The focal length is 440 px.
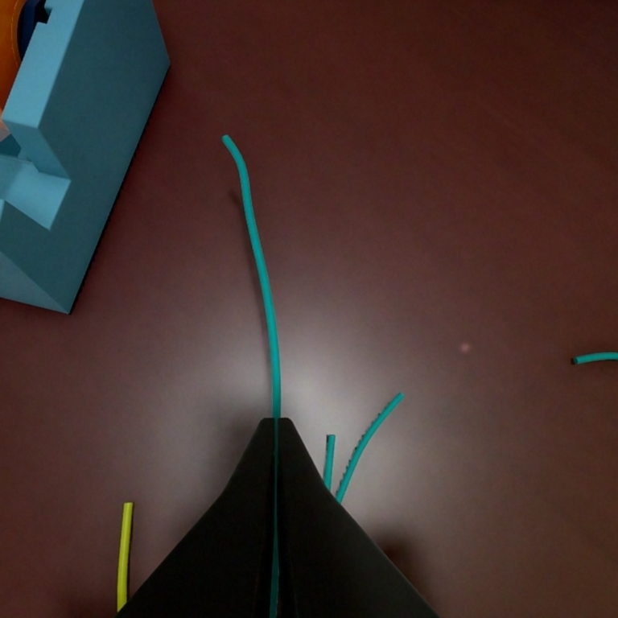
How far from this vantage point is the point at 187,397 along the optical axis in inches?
5.98

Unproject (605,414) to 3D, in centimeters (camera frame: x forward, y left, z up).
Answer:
(16.0, -10.7, -3.8)

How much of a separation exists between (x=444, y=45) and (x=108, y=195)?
6.35 inches

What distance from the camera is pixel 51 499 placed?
5.53 inches

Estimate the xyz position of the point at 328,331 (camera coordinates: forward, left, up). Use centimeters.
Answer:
(16.2, -0.7, -0.8)

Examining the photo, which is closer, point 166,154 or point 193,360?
point 193,360

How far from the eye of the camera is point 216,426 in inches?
5.90

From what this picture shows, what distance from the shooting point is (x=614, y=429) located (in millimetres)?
159

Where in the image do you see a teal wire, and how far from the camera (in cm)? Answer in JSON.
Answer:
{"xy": [376, 423], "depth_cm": 14.9}

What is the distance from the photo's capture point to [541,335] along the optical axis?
16.7 cm

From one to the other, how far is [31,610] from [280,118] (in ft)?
0.62

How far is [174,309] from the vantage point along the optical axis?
160 millimetres

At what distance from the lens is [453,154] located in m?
0.19

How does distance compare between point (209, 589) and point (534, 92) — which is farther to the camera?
point (534, 92)

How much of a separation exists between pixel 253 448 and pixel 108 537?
0.08 metres

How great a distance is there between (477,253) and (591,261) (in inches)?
1.83

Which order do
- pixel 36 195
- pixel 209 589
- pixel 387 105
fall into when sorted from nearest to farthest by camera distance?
pixel 209 589, pixel 36 195, pixel 387 105

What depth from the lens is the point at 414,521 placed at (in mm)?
146
